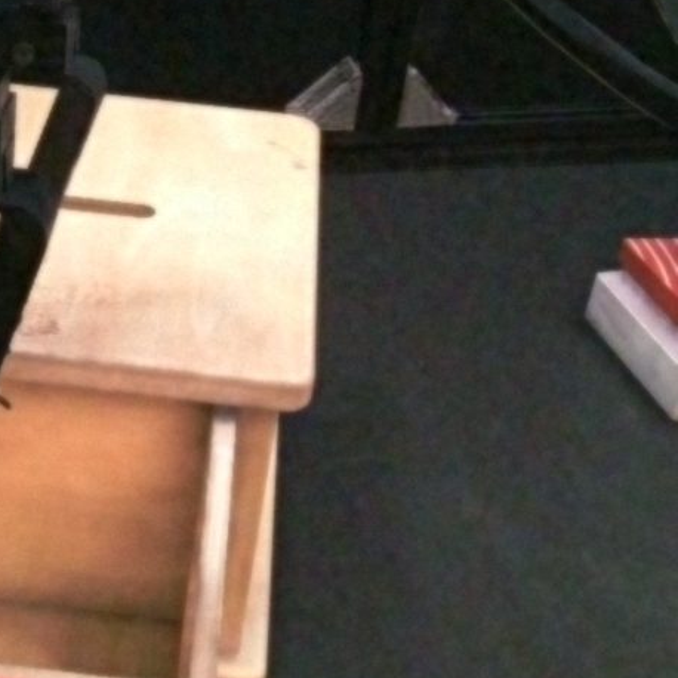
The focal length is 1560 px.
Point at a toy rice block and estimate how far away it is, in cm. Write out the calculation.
Location: (631, 313)
Edge pixels: (621, 360), (670, 318)
Size in pixels = √((670 − 621)² + (360 − 318)²) = 65 px
Physical size ≈ 2.4 cm
Distance from the camera = focal length × physical size ÷ size in pixels = 1560 × 2.4 ÷ 65 = 57.6 cm
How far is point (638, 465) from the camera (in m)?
0.534
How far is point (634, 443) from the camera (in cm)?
54.4
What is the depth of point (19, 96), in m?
0.484
